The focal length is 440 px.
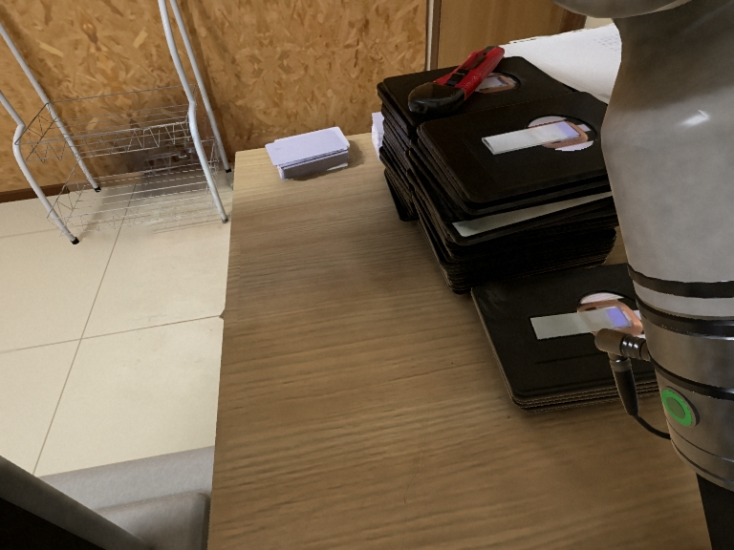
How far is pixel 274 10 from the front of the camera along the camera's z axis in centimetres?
157.3

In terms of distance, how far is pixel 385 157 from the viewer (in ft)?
1.547

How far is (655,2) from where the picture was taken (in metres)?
0.095

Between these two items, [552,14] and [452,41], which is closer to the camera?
[552,14]

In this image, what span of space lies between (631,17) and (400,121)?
26.4 cm

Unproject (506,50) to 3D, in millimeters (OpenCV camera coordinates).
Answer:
(158, -256, 496)

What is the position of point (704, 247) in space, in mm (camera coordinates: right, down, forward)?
(96, -8, 124)

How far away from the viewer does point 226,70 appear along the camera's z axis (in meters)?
1.685

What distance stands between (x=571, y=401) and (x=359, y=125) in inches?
71.21

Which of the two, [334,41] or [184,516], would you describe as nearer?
[184,516]

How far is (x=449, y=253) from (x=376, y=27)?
5.312 feet

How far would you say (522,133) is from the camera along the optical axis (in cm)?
32.7

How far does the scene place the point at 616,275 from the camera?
353 millimetres

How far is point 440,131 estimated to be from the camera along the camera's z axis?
33.7 cm

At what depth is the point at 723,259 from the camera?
0.402ft

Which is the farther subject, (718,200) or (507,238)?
(507,238)

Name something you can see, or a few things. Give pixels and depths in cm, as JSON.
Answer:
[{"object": "white card", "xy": [292, 153], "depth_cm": 52.6}, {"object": "black case", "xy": [467, 159], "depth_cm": 31.0}, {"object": "utility knife", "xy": [470, 76], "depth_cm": 39.4}]

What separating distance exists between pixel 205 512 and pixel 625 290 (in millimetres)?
652
